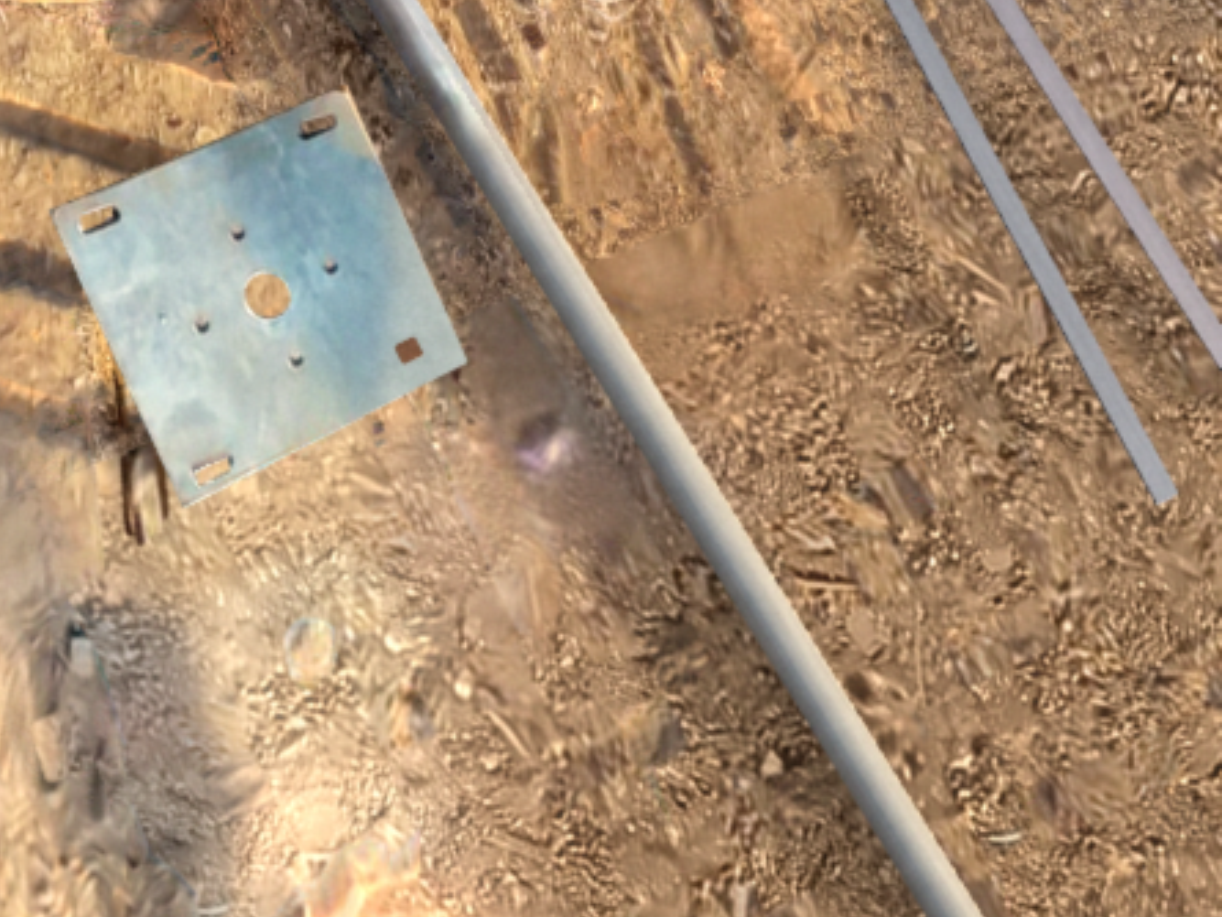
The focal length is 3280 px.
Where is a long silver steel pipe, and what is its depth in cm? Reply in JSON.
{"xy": [729, 558], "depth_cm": 308.5}
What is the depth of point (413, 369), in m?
2.987
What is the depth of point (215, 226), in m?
2.995
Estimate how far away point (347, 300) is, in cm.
299.5
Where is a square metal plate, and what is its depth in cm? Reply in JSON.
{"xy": [374, 278], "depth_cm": 300.5}
